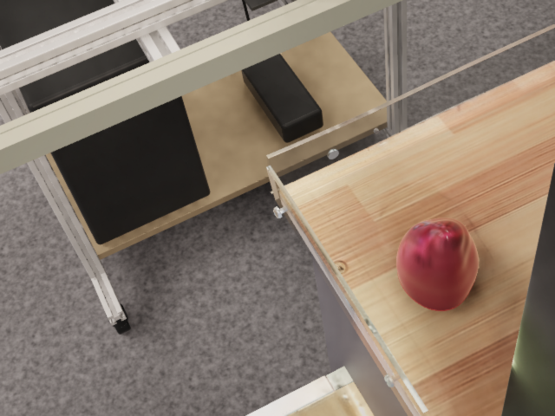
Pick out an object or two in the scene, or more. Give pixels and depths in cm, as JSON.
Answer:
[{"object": "red toy", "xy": [452, 255], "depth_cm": 41.9}]

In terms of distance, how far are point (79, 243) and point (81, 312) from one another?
0.490ft

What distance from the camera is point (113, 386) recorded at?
111.2cm

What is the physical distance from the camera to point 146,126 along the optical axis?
1016 mm

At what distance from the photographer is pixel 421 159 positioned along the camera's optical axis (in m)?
0.50

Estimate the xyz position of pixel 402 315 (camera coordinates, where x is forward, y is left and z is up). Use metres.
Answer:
(0.446, -0.063, -0.054)

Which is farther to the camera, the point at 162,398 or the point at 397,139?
the point at 162,398

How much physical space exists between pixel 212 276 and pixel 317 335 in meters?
0.17

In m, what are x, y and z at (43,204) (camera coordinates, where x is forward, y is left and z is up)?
(1.299, 0.341, 0.004)

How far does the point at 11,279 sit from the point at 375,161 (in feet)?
2.77

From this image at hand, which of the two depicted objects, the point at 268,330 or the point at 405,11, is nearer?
the point at 405,11

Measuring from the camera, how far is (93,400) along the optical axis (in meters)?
1.10

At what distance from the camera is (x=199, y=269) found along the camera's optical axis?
1.20 metres

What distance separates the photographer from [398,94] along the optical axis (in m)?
1.14

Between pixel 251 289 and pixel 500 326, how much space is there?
2.462ft

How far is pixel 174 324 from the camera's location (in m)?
1.15

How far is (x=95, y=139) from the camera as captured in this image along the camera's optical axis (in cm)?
99.6

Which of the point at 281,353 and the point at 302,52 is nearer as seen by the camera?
the point at 281,353
